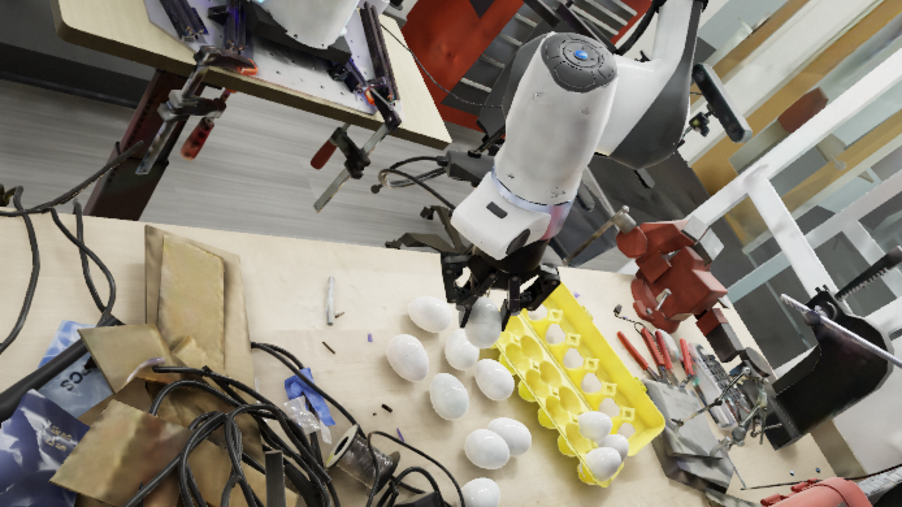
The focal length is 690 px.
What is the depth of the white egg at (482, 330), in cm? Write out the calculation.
Physical size ≈ 5.8 cm
Edges: (476, 347), (493, 301)
Apparent size = sqrt((493 - 476)^2 + (347 - 301)^2) = 49 px
Distance = focal length * physical size / apparent size = 690 * 5.8 / 49 = 81.7 cm
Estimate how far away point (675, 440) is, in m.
1.136
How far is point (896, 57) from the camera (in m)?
1.691
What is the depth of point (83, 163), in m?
1.865
